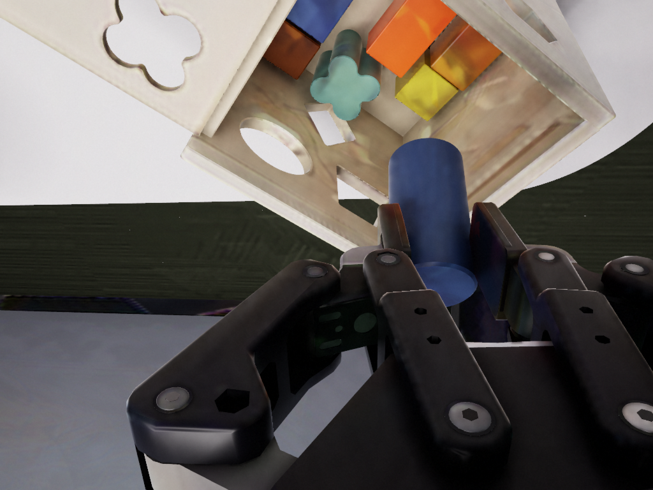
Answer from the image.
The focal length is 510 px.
### What depth would a depth sensor at the camera report for the green clover block at (337,74)?
approx. 31.5 centimetres

### how much do we translate the arm in the plane normal to the approach direction to target the green clover block at (337,74)
3.3 centimetres to the left, then 2.5 centimetres up

